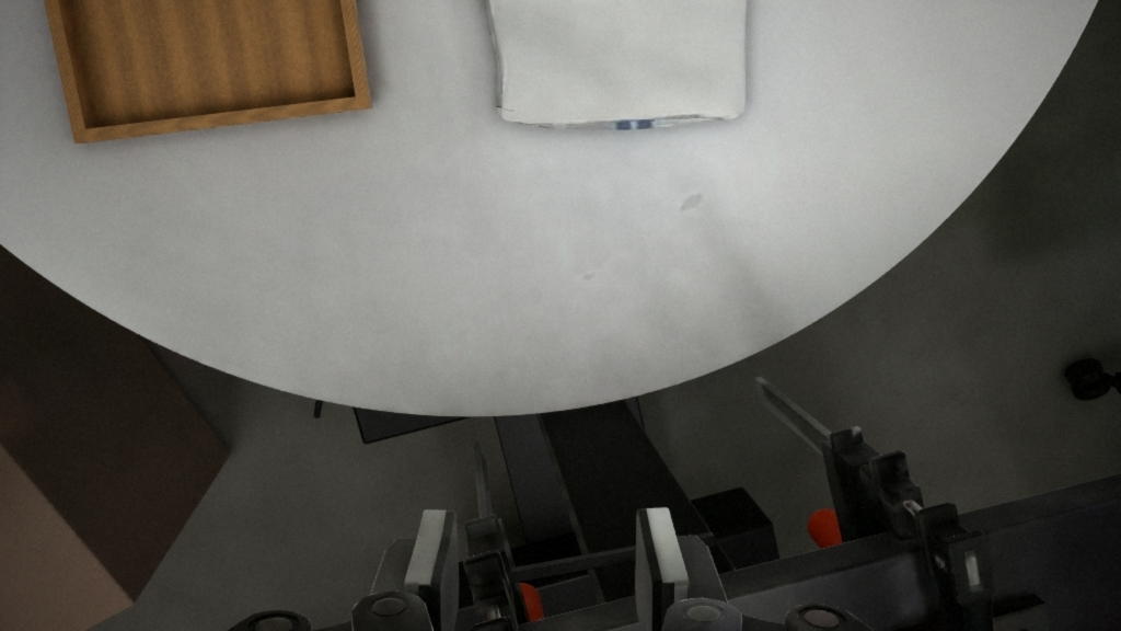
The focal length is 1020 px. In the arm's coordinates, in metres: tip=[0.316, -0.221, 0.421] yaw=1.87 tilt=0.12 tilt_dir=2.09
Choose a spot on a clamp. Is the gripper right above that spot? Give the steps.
Clamp: pixel (873, 482)
Spot straight below the gripper: (470, 247)
Offset right in the image ≈ 0.193 m
Offset up in the image ≈ -0.093 m
Image right, in the arm's axes = (cos(yaw), sin(yaw)) = (cos(1.87), sin(1.87)) = (-0.295, 0.956)
Image up, in the arm's axes = (-sin(yaw), cos(yaw)) = (-0.956, -0.295)
Move = offset right × image right + offset up × image up = 0.193 × (-0.295, 0.956) + (-0.093) × (-0.956, -0.295) = (0.032, 0.212) m
Goal = tip + move = (0.316, -0.221) + (0.032, 0.212) = (0.348, -0.009) m
Length of the move = √(0.032² + 0.212²) = 0.214 m
Lined up (within 0.02 m)? 0.214 ≥ 0.02, so no
